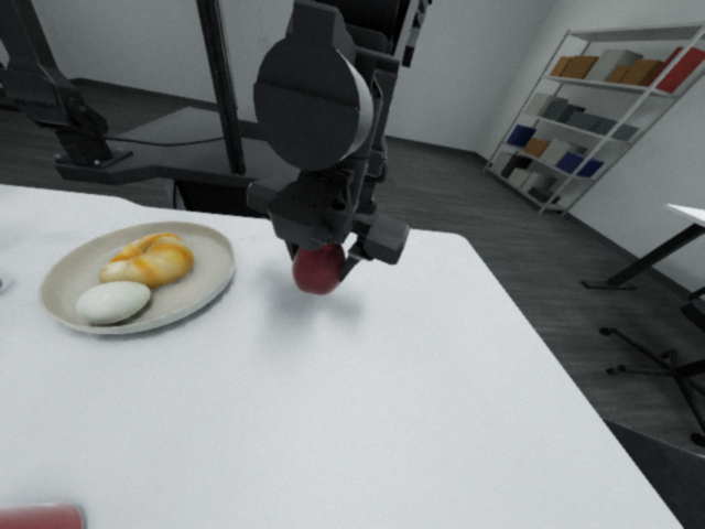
Question: At what distance from the camera does the white egg at [101, 308] appear?
a: 424 mm b: 238 mm c: 75 mm d: 134 mm
Answer: b

Question: Depth check: is pixel [88, 334] in front of pixel [15, 500] from the camera's point of view?
a: No b: Yes
Answer: a

Question: If I'm looking through this camera, how far away is pixel [165, 464]?
a: 194 mm b: 404 mm
Answer: a

Question: Distance from camera to pixel [268, 367]: does it exceed 100 mm?
a: Yes b: No
Answer: a

Question: Could you estimate how much farther pixel [532, 359] is from the camera than pixel [575, 514]?
a: 125 mm b: 186 mm c: 279 mm
Answer: a

Question: For this image, determine the depth of pixel [74, 453].
a: 189 mm b: 346 mm
Answer: a

